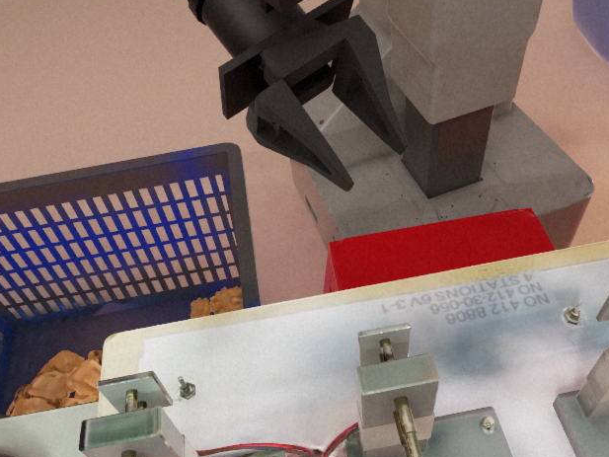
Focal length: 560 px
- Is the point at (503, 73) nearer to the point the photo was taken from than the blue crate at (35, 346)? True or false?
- True.
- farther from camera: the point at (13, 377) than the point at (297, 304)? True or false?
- True.
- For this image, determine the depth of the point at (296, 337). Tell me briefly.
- From the viewpoint of this photo, the point at (296, 337) is 296 mm away.
